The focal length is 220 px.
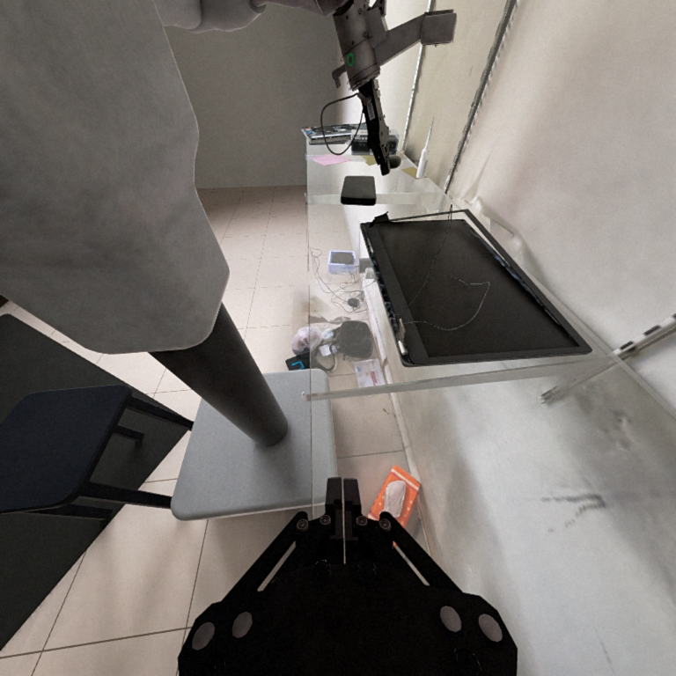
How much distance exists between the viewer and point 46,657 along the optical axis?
643 mm

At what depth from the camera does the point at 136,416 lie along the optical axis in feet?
3.510

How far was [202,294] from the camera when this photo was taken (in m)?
0.264

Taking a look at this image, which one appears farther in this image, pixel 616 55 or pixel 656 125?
pixel 616 55

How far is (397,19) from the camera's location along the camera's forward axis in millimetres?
797

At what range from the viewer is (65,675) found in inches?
24.55

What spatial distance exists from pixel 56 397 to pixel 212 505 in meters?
0.551

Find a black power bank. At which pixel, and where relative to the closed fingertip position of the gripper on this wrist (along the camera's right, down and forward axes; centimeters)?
(351, 189), offset (3.0, -44.1, 39.2)

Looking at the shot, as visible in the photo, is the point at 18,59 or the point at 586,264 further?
the point at 586,264

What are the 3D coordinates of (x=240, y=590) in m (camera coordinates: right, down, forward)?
(-0.033, 0.085, 0.074)

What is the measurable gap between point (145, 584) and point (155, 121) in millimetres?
1243

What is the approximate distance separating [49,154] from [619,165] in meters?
0.496

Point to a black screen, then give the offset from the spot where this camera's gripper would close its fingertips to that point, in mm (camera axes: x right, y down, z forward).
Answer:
[462,311], offset (160, -122, 154)

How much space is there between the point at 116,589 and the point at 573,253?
1477 mm

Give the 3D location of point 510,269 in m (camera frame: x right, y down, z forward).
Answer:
(0.272, -0.107, 0.346)

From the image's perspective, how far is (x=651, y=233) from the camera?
0.229m

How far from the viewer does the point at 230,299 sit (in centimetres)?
159.8

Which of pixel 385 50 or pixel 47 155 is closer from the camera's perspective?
pixel 47 155

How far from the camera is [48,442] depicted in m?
0.563
